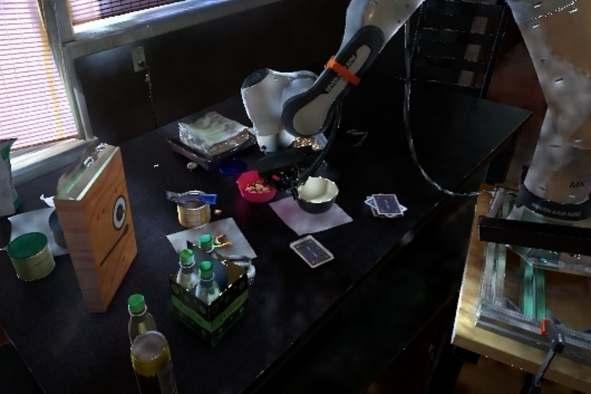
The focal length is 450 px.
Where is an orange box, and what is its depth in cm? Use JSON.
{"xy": [102, 186], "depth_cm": 86.6}
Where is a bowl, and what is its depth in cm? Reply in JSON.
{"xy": [316, 189], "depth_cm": 121.0}
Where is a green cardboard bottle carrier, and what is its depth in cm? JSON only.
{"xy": [192, 310], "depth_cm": 84.9}
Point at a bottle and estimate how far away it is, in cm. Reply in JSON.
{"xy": [206, 291], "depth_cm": 81.4}
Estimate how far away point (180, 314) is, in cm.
89.3
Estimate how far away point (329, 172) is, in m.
1.36
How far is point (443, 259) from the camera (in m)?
1.45
